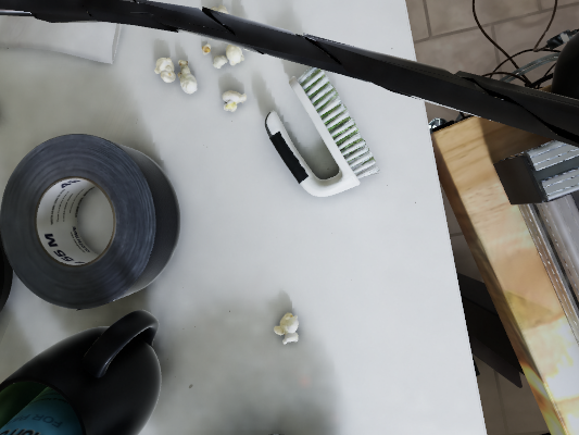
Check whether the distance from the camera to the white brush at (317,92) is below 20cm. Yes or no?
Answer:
no
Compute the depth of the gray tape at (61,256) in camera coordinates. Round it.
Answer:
27cm
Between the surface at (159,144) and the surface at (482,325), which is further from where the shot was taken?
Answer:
the surface at (482,325)
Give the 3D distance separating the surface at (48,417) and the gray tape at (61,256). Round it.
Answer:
13cm
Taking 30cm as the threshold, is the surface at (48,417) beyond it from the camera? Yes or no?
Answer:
no
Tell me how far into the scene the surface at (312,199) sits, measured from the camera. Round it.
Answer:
29cm
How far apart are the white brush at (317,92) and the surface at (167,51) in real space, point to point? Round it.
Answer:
16cm
